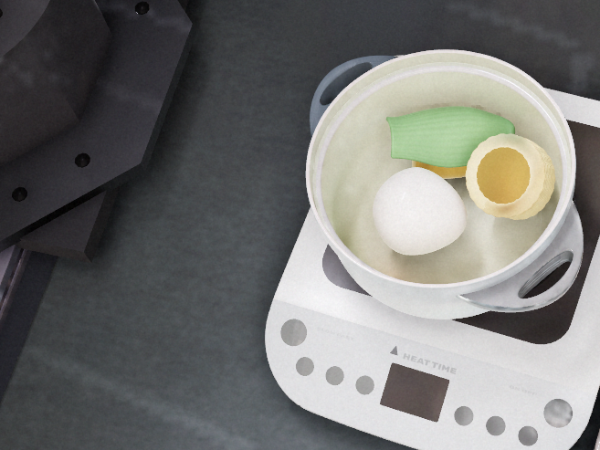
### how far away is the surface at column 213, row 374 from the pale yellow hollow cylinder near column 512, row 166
181 mm

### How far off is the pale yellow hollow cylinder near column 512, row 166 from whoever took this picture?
623 mm

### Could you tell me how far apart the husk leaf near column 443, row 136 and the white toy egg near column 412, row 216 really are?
47 mm

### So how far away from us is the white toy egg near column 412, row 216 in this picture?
626 mm

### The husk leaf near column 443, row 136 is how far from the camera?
651 mm

